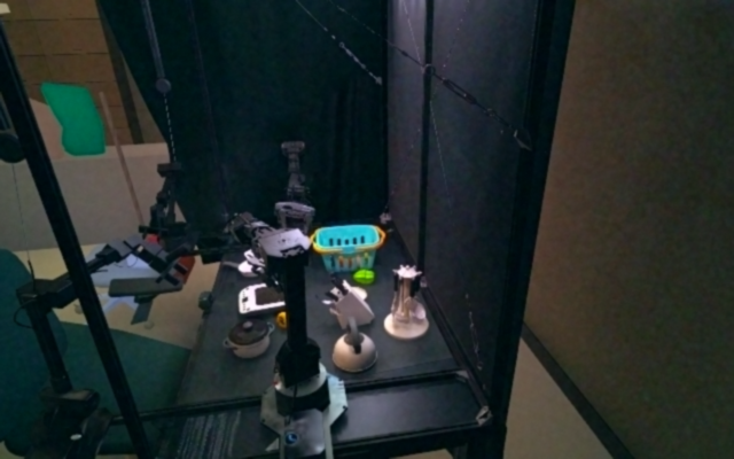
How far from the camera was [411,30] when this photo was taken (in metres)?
1.367

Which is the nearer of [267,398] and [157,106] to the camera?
[267,398]

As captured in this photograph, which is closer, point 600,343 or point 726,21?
point 726,21

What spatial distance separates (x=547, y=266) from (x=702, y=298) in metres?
0.816

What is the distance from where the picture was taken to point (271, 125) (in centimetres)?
179.8

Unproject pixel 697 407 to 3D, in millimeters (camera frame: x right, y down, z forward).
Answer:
(1032, 556, 1300)

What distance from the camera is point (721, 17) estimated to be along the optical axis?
1116mm

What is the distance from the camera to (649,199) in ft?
4.616

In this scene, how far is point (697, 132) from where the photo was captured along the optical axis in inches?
47.81

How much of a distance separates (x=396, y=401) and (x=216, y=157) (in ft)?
4.148

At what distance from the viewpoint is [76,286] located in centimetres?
66.1

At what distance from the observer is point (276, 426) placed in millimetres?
951

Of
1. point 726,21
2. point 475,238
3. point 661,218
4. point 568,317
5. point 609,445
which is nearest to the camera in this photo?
point 475,238

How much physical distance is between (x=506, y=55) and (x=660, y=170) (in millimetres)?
916

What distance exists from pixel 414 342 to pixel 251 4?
1372 millimetres

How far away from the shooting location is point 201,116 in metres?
1.731

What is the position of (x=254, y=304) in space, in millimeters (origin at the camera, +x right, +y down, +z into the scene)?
(-372, 248, 1373)
